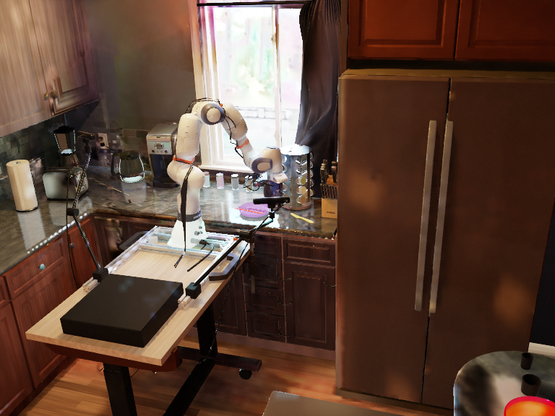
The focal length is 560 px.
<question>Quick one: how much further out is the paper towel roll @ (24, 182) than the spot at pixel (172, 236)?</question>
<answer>0.44 m</answer>
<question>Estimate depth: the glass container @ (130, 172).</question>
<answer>3.65 m</answer>
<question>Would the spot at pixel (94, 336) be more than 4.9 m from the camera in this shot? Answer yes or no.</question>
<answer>no</answer>
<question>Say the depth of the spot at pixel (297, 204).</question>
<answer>3.17 m</answer>
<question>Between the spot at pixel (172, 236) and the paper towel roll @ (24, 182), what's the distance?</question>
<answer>1.08 m</answer>
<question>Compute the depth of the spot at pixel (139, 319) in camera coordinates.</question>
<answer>2.15 m</answer>
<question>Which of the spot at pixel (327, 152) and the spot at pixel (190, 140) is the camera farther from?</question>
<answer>the spot at pixel (327, 152)</answer>
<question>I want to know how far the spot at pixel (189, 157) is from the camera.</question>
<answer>2.73 m</answer>
